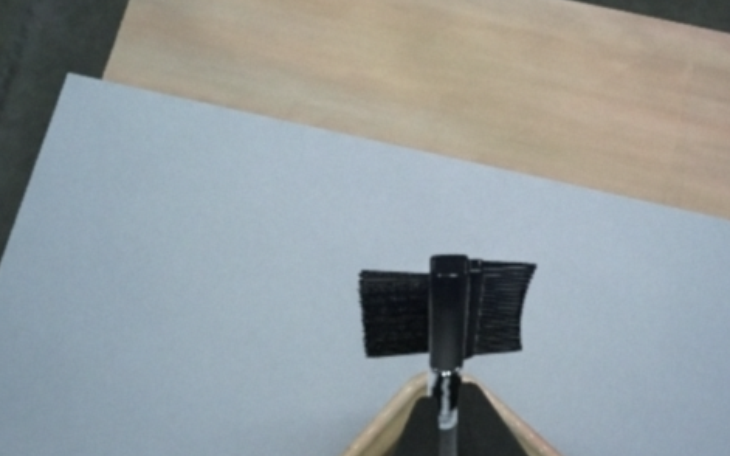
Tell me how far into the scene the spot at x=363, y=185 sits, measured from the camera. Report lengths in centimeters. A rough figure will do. Roughly 42 cm
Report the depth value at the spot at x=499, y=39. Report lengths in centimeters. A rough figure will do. Roughly 46 cm
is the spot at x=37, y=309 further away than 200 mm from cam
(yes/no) Yes
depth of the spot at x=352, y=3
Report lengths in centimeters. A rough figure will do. Roughly 47 cm
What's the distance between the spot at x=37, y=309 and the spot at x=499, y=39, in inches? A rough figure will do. Roughly 10 in
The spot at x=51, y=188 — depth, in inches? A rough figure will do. Roughly 17 in
